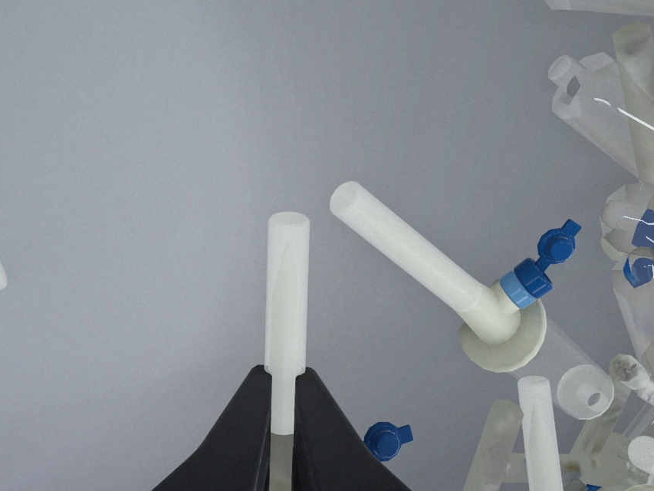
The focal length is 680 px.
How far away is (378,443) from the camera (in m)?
0.118

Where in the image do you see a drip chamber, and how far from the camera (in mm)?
[514,317], 131 mm

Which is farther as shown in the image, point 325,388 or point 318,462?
point 325,388

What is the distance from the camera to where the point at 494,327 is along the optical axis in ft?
0.425

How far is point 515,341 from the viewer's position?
0.131m

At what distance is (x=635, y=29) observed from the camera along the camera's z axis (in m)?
0.119

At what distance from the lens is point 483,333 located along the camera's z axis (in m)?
0.131

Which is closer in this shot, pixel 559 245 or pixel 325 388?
pixel 325 388

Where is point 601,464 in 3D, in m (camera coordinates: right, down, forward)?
(0.069, 0.055, 0.174)

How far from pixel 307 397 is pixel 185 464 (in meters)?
0.026

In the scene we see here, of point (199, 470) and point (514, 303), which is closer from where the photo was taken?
point (199, 470)

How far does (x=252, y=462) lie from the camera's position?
0.250 ft

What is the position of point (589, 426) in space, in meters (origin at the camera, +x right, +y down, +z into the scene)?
(0.066, 0.046, 0.174)

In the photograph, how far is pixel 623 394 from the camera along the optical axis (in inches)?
6.72

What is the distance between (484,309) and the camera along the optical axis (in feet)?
0.415

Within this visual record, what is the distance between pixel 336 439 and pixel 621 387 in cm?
11.3

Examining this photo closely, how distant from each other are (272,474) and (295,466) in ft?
0.035
